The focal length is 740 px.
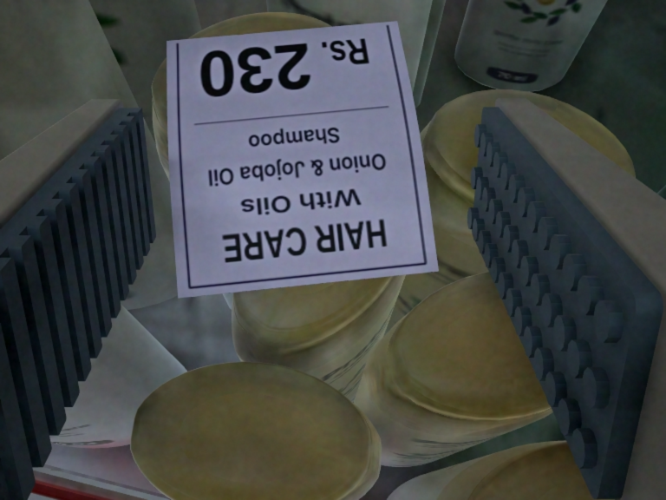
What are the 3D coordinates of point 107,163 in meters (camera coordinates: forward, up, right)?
(0.083, 0.010, -0.025)

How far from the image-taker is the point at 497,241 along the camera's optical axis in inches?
3.63

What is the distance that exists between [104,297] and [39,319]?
1.9 centimetres

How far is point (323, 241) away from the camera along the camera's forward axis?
117mm

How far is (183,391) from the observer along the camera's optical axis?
0.362 feet

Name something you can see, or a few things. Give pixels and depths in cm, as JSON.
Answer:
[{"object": "little gold lidded bottle", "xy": [237, 23], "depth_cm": 13.2}, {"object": "white price label", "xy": [331, 127], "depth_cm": 12.1}]

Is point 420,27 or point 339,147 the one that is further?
point 420,27

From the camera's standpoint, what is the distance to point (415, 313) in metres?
0.115

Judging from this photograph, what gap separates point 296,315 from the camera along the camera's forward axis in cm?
11.4

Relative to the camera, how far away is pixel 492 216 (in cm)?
9.0

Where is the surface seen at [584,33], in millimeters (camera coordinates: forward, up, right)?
(249, 73, 85)

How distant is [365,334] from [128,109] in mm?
60

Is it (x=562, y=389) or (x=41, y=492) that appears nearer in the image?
(x=562, y=389)

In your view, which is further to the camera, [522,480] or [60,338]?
[522,480]

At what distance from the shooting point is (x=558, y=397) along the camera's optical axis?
6.6cm

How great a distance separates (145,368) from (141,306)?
0.075 metres

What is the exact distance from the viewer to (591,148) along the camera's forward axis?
0.080m

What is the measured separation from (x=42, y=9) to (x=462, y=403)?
8.8 centimetres
